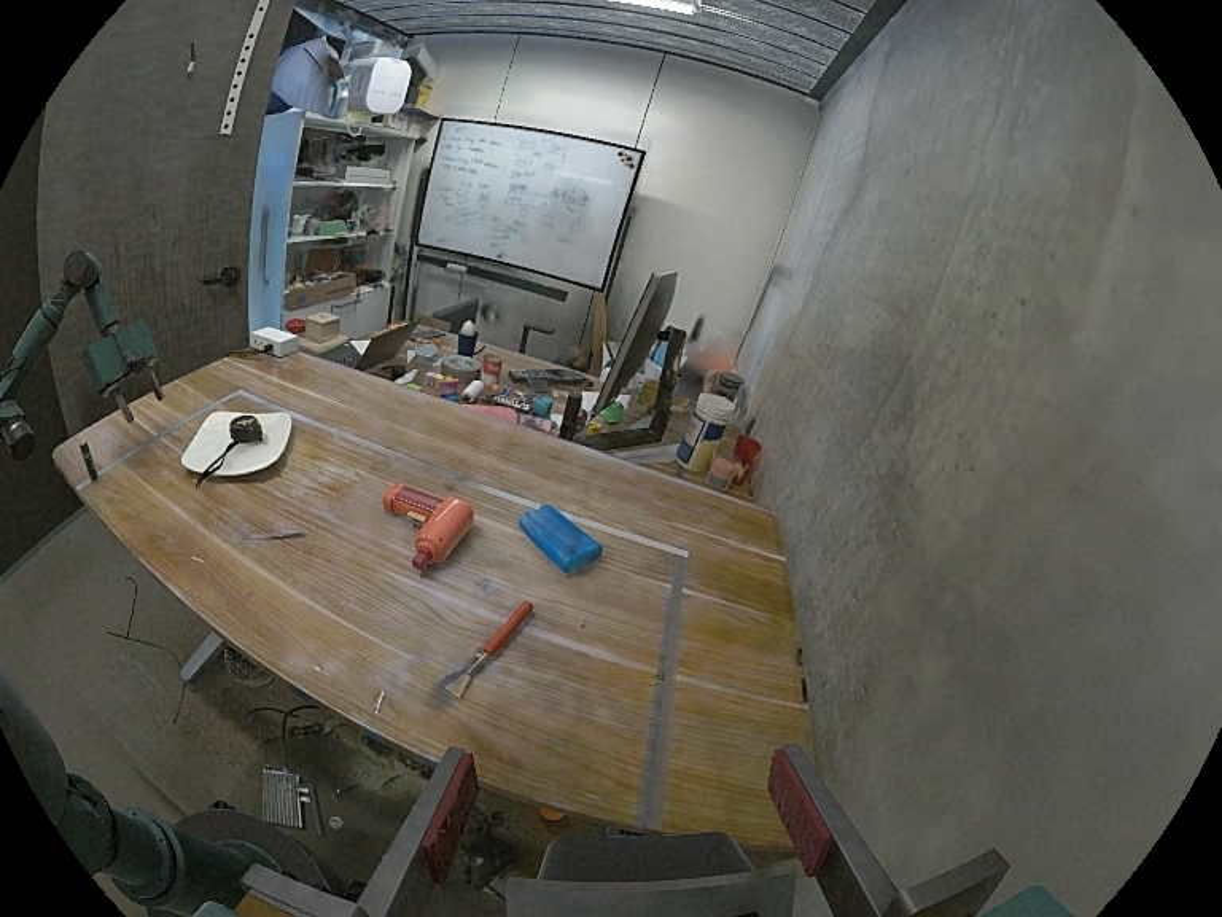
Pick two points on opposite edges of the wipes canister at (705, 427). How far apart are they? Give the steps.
Actual size ~ 22.7 cm
Opposite edges: (687, 469), (719, 396)
Size in pixels = sqrt((719 - 687)**2 + (469 - 396)**2) = 80 px
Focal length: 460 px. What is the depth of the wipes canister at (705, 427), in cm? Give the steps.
Distance = focal length * actual size / size in pixels = 460 * 22.7 / 80 = 130.5 cm
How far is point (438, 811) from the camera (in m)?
0.08
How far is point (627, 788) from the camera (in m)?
0.41
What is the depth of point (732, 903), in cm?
2.7
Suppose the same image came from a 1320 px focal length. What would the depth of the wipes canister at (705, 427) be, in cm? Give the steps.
Distance = focal length * actual size / size in pixels = 1320 * 22.7 / 80 = 374.6 cm
